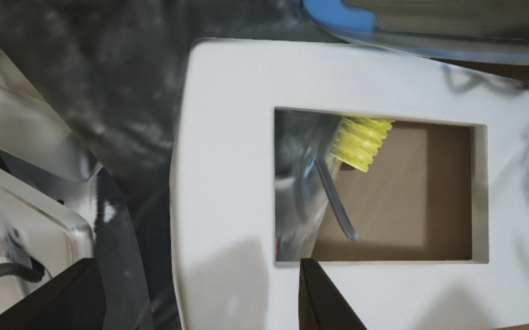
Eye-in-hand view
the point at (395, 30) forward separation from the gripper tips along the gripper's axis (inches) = 2.1
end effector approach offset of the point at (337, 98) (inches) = 2.0
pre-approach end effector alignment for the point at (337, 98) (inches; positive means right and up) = [+1.3, +0.8]
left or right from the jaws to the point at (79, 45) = left
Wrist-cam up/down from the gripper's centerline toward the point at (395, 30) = up
